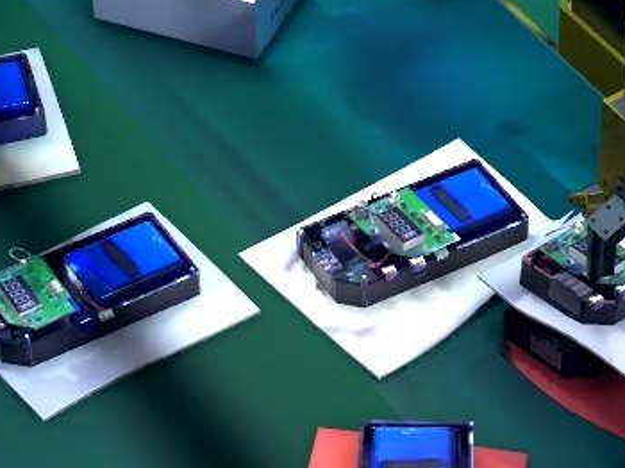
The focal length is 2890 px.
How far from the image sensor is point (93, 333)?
2.640 meters

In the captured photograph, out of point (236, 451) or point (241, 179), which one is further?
point (241, 179)

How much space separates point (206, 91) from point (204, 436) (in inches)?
18.42

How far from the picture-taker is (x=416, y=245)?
266.4 centimetres

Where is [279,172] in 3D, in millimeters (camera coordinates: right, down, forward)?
(-32, -60, 2811)

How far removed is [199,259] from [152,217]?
0.060m

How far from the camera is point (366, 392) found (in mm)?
2596

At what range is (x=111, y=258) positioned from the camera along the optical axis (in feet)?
8.778

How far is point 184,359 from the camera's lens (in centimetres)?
263.2

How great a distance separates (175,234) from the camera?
2.745 m

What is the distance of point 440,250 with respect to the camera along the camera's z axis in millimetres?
2666

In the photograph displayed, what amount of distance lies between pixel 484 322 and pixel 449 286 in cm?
5.3

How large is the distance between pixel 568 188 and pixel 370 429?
0.389 metres

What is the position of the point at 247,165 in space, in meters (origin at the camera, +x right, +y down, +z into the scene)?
(-0.064, -0.067, 2.820)

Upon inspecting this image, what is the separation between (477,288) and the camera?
2.675m

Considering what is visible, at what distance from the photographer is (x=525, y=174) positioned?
2798 millimetres

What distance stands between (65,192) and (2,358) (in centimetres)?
23.8

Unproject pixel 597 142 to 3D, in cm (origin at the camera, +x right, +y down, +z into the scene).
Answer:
(27.8, -9.0, 282.8)

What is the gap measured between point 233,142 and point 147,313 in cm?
25.7
